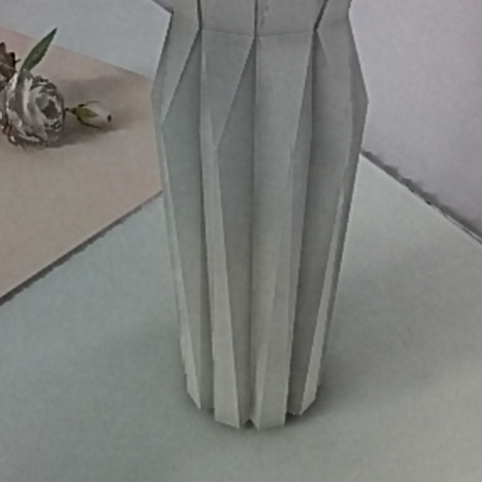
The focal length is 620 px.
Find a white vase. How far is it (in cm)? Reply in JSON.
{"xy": [240, 164], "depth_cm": 21.8}
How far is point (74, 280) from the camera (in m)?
0.413
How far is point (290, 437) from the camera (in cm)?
32.1
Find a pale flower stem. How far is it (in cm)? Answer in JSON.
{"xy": [7, 93], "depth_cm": 50.8}
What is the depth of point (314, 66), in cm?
20.4
